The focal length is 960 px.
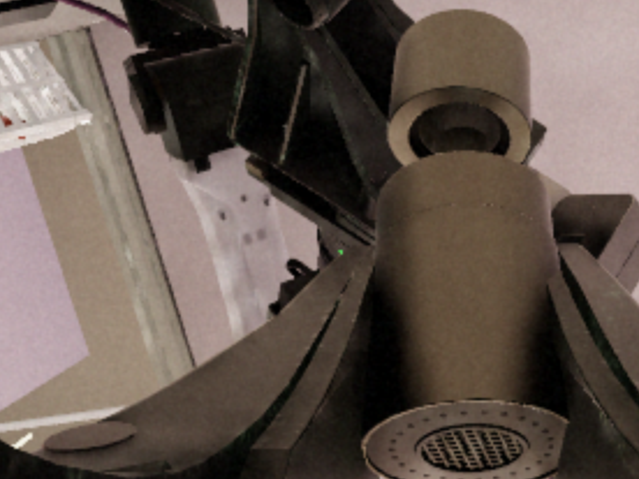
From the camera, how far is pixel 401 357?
0.12 m

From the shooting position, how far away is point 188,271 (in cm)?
108.9

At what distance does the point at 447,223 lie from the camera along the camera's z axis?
0.13m

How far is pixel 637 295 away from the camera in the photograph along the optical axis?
946 mm

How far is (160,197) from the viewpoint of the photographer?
3.544 feet

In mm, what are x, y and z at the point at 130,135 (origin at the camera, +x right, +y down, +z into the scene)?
(-199, -114, 1075)

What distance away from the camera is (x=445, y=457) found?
0.13 metres

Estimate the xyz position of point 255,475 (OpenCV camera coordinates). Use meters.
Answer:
(-0.005, 0.019, 0.080)

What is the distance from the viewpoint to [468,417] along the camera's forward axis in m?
0.12

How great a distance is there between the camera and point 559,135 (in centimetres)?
93.6

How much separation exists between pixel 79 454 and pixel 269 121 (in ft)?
1.01
